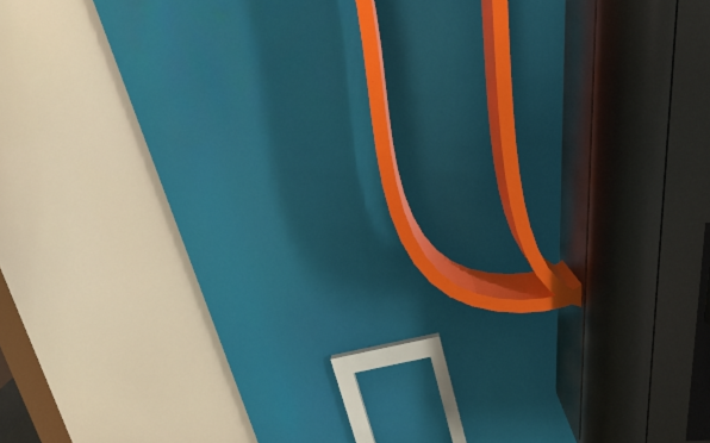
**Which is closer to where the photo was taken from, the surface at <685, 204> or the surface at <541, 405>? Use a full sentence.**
Measured from the camera, the closer of the surface at <685, 204> and the surface at <541, 405> is the surface at <685, 204>.

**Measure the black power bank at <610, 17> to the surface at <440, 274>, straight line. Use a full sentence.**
The black power bank at <610, 17> and the surface at <440, 274> sit about 0.031 m from each other.

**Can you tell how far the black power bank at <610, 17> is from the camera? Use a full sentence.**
The camera sees the black power bank at <610, 17> at a depth of 0.064 m.

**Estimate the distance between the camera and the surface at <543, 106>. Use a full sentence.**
The surface at <543, 106> appears at a camera distance of 0.087 m.

